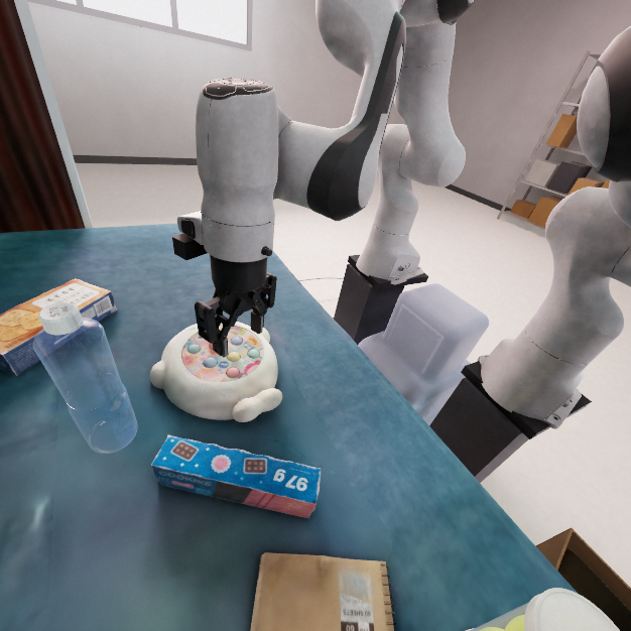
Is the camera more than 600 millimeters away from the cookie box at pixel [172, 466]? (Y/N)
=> N.
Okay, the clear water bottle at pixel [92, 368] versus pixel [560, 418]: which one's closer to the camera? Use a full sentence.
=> From the camera's viewpoint, the closer of the clear water bottle at pixel [92, 368] and pixel [560, 418] is the clear water bottle at pixel [92, 368].
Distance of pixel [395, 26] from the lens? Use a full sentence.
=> By my estimate, pixel [395, 26] is 352 millimeters from the camera.
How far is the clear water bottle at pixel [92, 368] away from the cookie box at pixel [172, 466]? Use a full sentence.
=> distance from the clear water bottle at pixel [92, 368] to the cookie box at pixel [172, 466] is roughly 153 millimeters
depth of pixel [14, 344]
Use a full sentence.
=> The distance from the camera to pixel [14, 344] is 484 millimeters.
